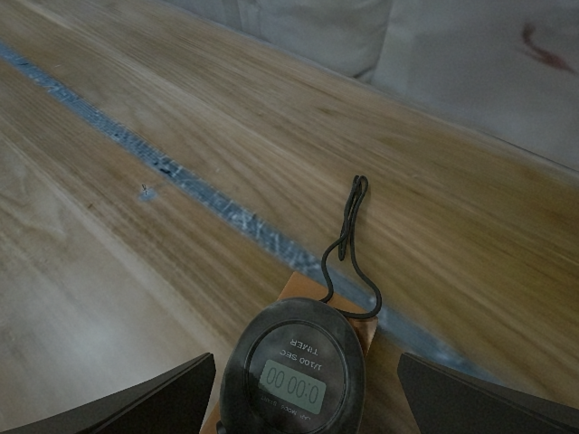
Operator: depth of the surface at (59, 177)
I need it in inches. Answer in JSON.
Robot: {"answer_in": 9.8}
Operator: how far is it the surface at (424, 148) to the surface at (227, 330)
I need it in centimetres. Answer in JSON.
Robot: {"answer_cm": 26.0}
